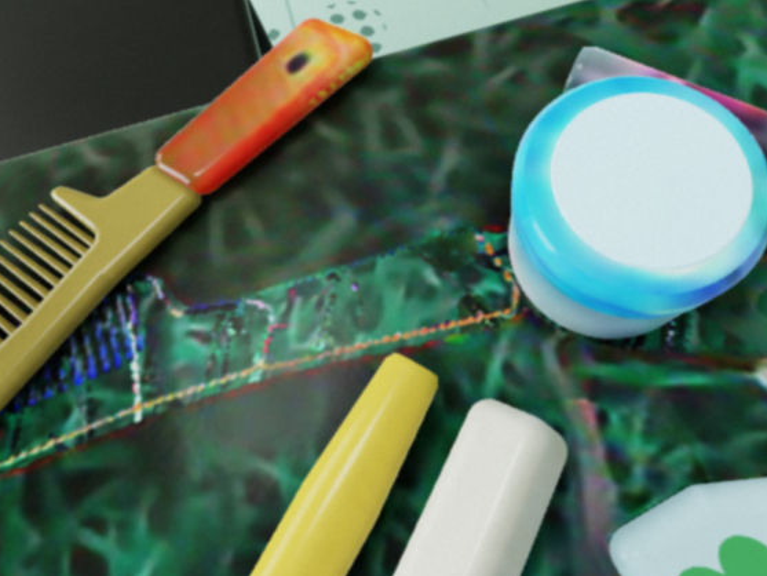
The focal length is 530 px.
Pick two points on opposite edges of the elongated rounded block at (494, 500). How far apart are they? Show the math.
True size ≈ 2.4 cm
Edges: (440, 475), (540, 521)
Size in the image = √((540 − 440)² + (521 − 475)²) = 110 px
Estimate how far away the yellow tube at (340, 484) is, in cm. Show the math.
True size ≈ 1.7 cm
Edges: (312, 468), (381, 507)
Size in the image = √((381 − 312)² + (507 − 468)²) = 79 px
Depth = focal length × true size / size in the image = 530 × 1.7 / 79 = 11.4 cm
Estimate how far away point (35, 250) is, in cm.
14.5
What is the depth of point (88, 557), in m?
0.12
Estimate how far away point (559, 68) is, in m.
0.17
